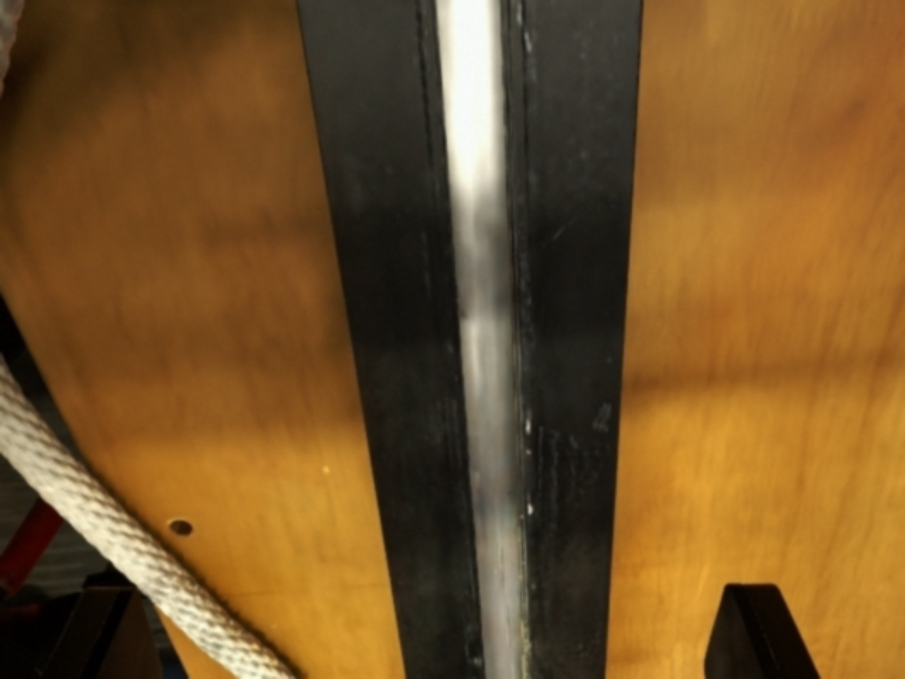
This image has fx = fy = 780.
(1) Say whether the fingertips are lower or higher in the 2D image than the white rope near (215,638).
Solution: Higher
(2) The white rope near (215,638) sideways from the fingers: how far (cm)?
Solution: Left by 9.5 centimeters
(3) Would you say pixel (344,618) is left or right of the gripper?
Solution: Left
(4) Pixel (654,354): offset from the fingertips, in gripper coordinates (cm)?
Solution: Right by 7.1 centimeters, then down by 4.3 centimeters, then forward by 13.0 centimeters
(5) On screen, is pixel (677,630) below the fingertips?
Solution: Yes
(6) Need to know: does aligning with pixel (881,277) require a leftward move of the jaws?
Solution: No
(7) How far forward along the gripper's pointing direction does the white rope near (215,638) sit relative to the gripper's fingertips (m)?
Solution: 0.118 meters
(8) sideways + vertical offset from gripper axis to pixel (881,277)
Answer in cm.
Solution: Right by 13.9 centimeters, then down by 1.4 centimeters
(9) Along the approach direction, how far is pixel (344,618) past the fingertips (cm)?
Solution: 13.2 centimeters
